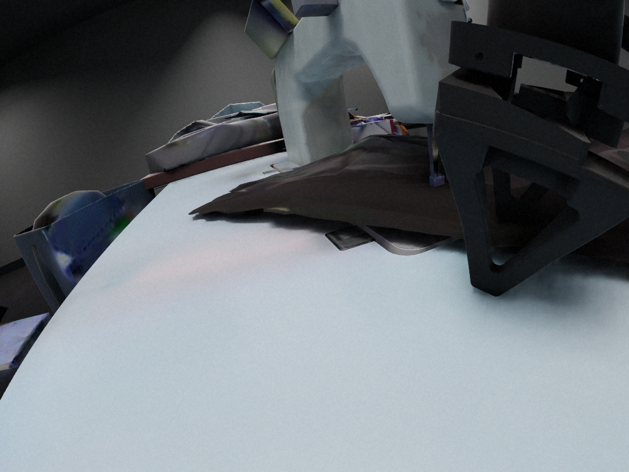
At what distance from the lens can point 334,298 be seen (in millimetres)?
141

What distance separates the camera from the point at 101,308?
0.548 ft

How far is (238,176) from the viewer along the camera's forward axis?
0.538m

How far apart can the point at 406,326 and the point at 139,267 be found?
0.213m

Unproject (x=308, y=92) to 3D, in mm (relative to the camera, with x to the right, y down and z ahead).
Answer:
(-9, -219, 425)

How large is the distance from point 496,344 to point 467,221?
4.7 cm

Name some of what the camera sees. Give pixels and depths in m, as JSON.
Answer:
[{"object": "folded grey fabric", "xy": [215, 144], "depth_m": 0.718}]

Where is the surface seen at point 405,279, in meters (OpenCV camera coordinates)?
(0.045, 0.021, 0.143)

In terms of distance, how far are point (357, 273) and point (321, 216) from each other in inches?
2.48

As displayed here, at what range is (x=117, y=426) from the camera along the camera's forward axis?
0.081 m

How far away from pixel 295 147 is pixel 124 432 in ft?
1.557

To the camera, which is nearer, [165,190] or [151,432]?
[151,432]

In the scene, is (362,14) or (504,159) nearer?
(504,159)

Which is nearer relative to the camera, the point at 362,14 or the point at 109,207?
the point at 362,14

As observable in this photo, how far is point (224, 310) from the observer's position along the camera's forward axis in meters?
0.147

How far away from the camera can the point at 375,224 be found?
18.2cm

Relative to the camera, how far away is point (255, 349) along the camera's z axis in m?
0.116

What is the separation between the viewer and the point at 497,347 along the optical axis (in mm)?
89
